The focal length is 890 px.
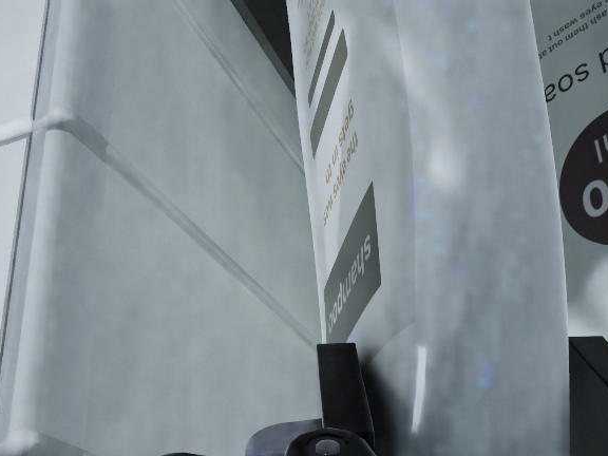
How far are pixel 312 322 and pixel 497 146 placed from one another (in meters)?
0.190

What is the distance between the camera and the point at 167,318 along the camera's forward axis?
0.220m

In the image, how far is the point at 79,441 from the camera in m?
0.174

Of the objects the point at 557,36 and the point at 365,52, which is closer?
the point at 365,52

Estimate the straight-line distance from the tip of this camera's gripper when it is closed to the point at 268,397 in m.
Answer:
0.110

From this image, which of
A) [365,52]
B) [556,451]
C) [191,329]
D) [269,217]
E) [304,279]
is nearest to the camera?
[556,451]

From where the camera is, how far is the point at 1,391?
0.168 metres

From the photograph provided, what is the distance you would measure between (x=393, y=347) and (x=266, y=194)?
166mm

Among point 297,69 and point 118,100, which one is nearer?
point 118,100

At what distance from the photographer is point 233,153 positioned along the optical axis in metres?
0.288

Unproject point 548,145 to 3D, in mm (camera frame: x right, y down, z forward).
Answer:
(41, -14, 149)

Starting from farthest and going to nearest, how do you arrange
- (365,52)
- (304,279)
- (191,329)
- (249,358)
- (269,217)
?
(304,279), (269,217), (249,358), (191,329), (365,52)

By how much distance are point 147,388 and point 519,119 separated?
10.6cm

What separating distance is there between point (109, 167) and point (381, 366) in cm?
9.0

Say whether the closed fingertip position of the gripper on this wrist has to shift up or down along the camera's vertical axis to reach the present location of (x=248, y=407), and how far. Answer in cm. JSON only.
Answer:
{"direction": "down", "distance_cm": 2.1}

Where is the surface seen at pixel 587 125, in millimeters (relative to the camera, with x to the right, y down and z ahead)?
(83, -30, 264)

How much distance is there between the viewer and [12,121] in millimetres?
202

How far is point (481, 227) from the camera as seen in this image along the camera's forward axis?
0.461ft

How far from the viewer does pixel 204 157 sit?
0.867 feet

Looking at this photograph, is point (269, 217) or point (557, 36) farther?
point (269, 217)

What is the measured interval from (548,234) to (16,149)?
4.64 inches

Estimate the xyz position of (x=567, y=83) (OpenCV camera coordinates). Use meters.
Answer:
(0.081, -0.044, 0.274)

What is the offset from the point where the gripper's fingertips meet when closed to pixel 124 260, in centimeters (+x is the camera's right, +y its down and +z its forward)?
(-7.1, -2.3, 3.5)

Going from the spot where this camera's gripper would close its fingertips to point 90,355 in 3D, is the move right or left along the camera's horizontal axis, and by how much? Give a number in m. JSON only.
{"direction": "left", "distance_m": 0.073}

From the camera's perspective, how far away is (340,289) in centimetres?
18.8

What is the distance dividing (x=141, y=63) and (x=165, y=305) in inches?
2.62

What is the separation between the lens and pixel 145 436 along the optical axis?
0.198 m
